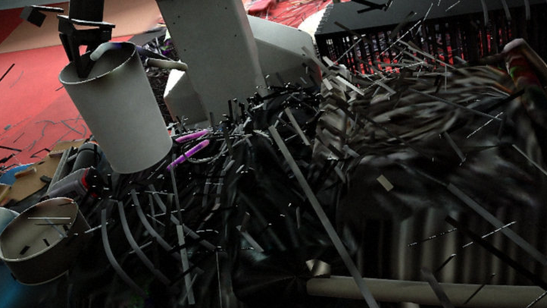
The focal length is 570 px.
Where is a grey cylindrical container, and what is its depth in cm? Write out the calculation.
Pixel: (129, 92)
Edge pixels: (105, 43), (169, 150)
Apparent span = sqrt((169 - 105)^2 + (150 - 43)^2) = 125 px
Real span ≈ 21.7 cm
Distance from the camera = focal length * real span / apparent span = 570 * 21.7 / 125 = 99.0 cm
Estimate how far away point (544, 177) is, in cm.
66.1
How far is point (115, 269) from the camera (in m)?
0.79
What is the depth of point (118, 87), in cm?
91.0
